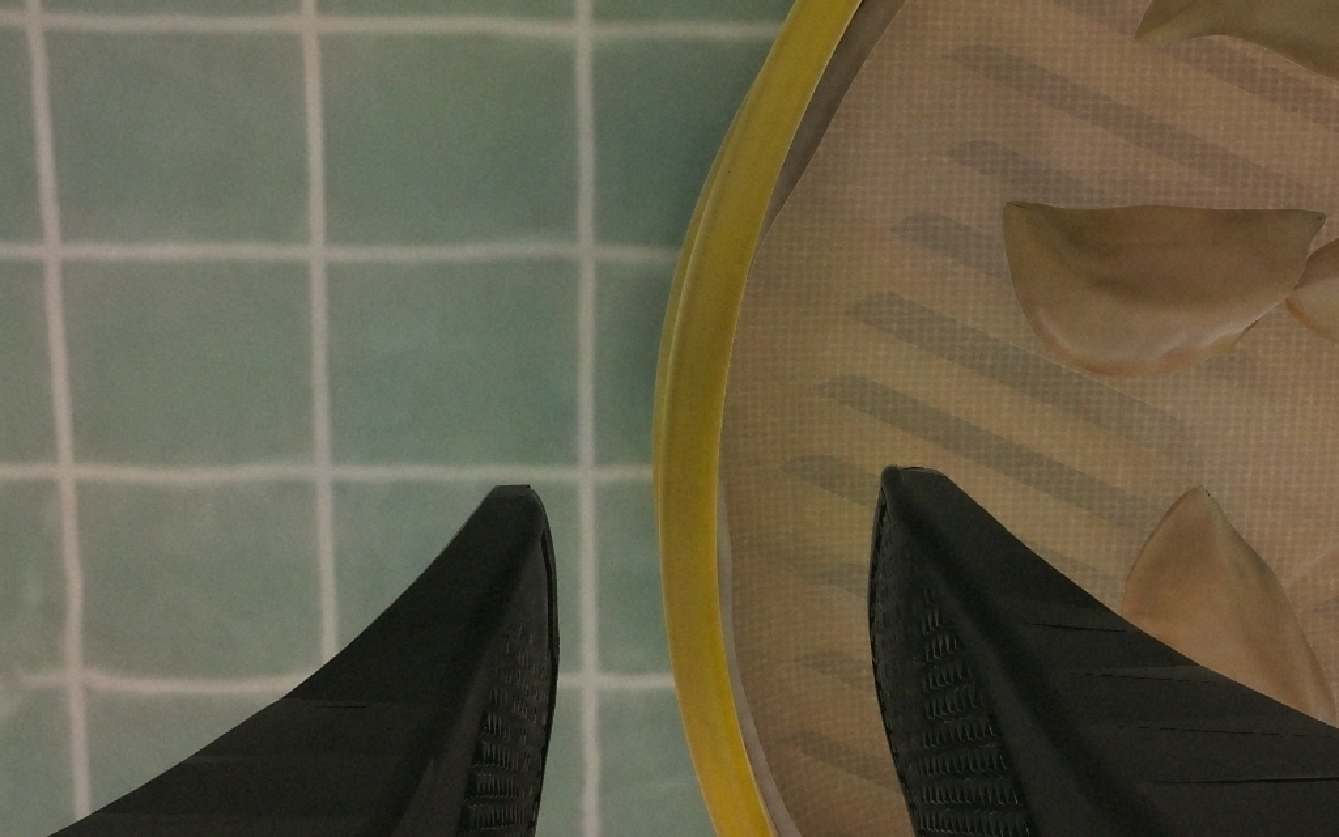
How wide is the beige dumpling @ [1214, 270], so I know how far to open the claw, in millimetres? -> Something like 25 mm.
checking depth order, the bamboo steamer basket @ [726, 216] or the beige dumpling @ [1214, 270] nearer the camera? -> The bamboo steamer basket is nearer.
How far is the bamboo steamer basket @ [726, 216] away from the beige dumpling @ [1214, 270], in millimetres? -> 78 mm
